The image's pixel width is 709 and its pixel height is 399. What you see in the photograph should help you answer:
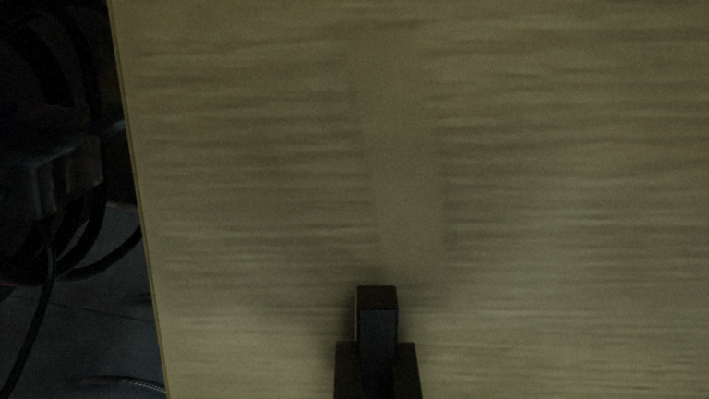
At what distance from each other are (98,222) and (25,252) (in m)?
0.045

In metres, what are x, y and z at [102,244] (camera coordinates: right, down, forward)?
(-0.369, 0.065, 0.803)

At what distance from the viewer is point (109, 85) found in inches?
32.69

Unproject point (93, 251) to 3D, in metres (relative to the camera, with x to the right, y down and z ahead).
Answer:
(-0.370, 0.074, 0.781)

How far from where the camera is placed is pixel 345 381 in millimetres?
134

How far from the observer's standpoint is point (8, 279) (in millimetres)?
205

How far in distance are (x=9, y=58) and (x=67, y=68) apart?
0.089 metres

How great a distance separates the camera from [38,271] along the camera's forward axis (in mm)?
230

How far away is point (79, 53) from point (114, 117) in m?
0.039

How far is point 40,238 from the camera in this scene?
0.262 m

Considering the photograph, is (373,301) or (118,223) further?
(118,223)

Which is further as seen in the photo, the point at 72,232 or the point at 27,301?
the point at 27,301

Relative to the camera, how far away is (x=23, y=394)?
53.6 centimetres

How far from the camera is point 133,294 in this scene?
2.345ft

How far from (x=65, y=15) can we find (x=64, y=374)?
1.476 ft

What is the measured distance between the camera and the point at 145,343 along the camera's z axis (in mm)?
639

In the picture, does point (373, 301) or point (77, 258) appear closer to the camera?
point (373, 301)
